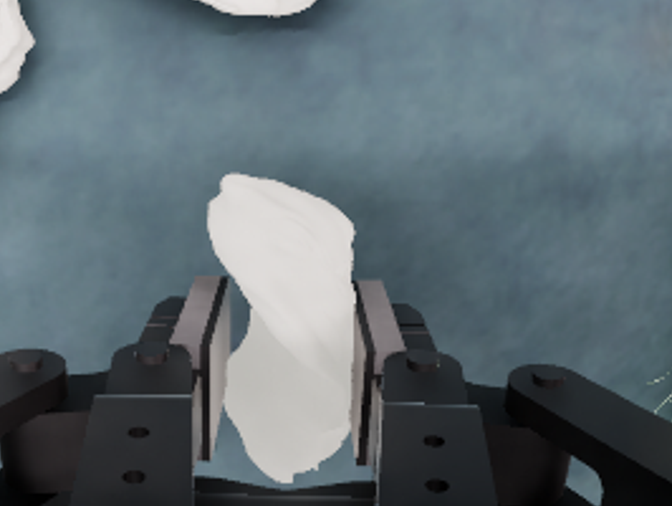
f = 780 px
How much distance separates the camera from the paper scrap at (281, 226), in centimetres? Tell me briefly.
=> 13.9 cm or so.
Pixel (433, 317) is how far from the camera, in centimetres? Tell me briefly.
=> Roughly 20.4 cm.
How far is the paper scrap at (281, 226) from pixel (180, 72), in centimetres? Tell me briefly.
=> 6.1 cm
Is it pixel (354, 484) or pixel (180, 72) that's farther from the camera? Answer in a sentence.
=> The farther one is pixel (180, 72).
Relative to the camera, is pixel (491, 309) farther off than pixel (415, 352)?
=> yes
